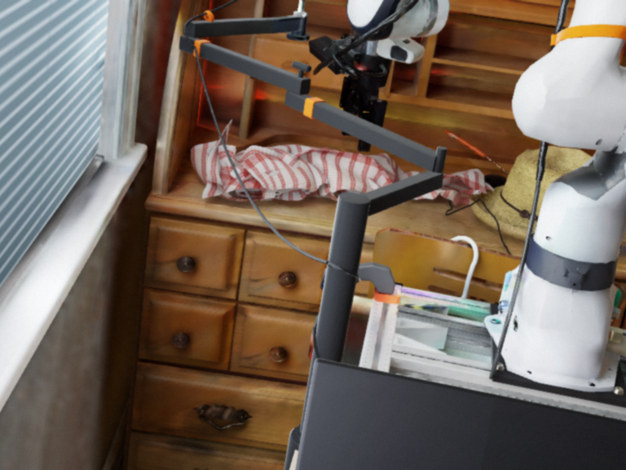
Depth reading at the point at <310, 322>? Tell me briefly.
Its depth is about 6 feet.
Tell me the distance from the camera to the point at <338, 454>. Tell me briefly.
Close to 3 feet.
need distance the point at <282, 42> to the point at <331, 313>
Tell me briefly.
Best guess: 4 feet.
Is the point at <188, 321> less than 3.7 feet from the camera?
No.
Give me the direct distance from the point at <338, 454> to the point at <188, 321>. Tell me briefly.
4 feet or so.
